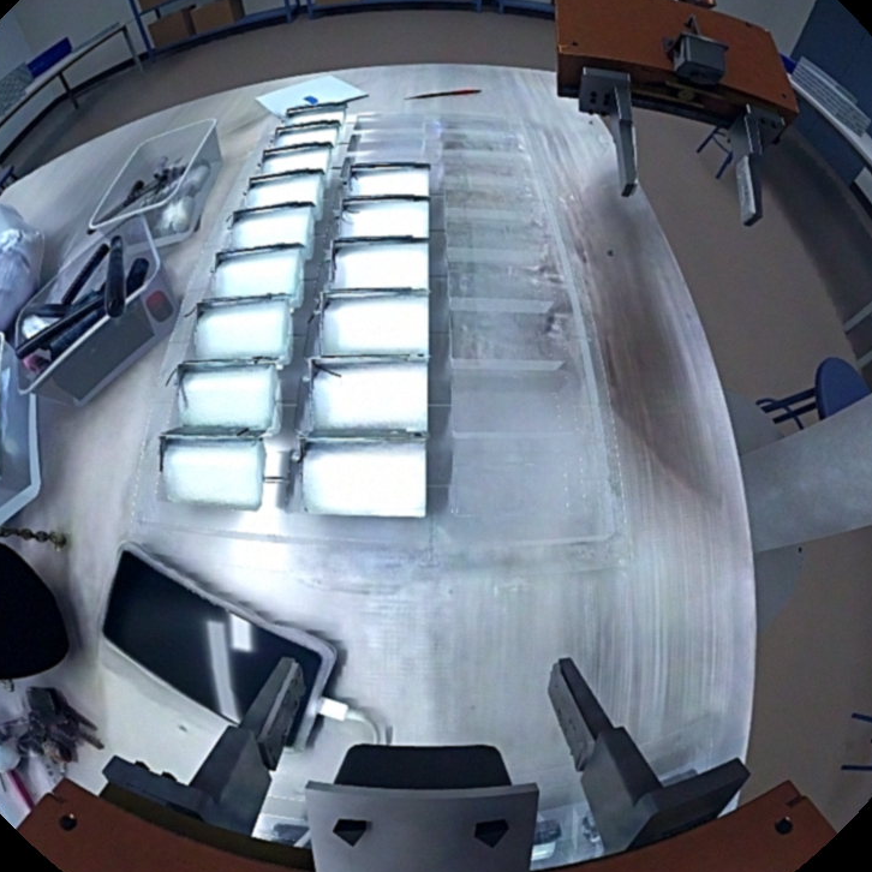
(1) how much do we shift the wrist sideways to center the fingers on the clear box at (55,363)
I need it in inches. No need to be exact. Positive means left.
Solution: 10
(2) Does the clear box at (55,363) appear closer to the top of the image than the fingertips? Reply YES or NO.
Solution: YES
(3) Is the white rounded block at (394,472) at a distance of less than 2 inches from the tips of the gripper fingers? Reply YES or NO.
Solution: NO
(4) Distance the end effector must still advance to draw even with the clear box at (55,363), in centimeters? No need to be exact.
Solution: 10
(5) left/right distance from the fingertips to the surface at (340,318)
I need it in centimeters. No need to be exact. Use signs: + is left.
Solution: 5
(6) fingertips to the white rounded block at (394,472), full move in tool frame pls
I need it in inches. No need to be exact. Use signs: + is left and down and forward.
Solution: [1, -2, 4]
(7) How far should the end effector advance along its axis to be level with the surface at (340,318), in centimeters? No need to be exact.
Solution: 14
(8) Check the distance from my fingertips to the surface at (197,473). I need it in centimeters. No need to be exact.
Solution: 17
